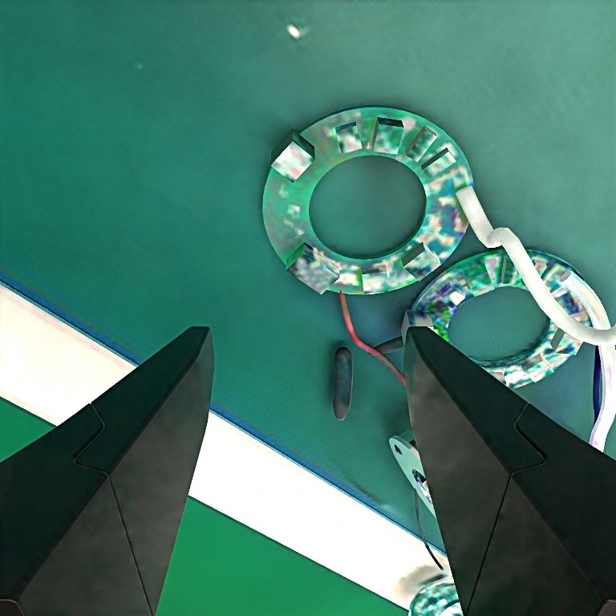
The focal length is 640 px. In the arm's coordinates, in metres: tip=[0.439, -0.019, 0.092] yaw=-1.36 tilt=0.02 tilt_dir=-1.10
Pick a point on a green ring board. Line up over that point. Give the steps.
Green ring board: pixel (281, 197)
Going straight down, the gripper lands at: (304, 203)
Offset right in the picture ≈ -0.006 m
Offset up in the picture ≈ 0.002 m
Picture right, in the arm's axes = (cos(yaw), sin(yaw)) = (cos(-1.36), sin(-1.36)) = (0.209, -0.978)
Picture up, in the arm's axes = (-sin(yaw), cos(yaw)) = (0.978, 0.209)
Move = offset right × picture right + offset up × picture up = -0.006 × (0.209, -0.978) + 0.002 × (0.978, 0.209) = (0.001, 0.006) m
Target = tip + move = (0.439, -0.019) + (0.001, 0.006) = (0.440, -0.013) m
Distance to move = √(0.001² + 0.006²) = 0.006 m
Lined up before moving (within 0.02 m)? 0.006 < 0.02, so yes
